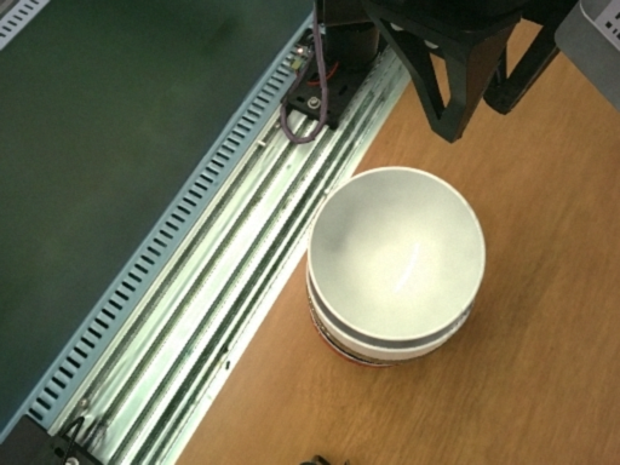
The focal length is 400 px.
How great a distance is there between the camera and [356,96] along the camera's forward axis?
18.84 inches

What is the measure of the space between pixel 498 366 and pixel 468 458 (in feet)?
0.282

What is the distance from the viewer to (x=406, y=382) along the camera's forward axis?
0.378m

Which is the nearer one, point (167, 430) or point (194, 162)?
point (167, 430)

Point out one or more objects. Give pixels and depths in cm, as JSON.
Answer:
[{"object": "bowl", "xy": [391, 286], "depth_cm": 31.0}]

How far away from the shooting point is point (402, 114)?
1.551 ft

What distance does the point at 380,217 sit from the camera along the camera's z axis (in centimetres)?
31.4

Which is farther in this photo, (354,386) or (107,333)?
(107,333)

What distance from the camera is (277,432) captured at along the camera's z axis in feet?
1.214

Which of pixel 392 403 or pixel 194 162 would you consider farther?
pixel 194 162

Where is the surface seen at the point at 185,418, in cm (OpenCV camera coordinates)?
(-12.3, 18.3, 39.6)

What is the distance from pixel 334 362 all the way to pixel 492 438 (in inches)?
6.04

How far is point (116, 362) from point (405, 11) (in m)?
0.399

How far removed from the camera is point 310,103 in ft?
1.514

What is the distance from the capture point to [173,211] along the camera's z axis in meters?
0.452

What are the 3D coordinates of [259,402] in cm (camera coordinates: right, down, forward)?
(-4.8, 16.1, 37.9)

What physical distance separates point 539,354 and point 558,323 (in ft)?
0.119

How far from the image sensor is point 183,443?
1.247 feet
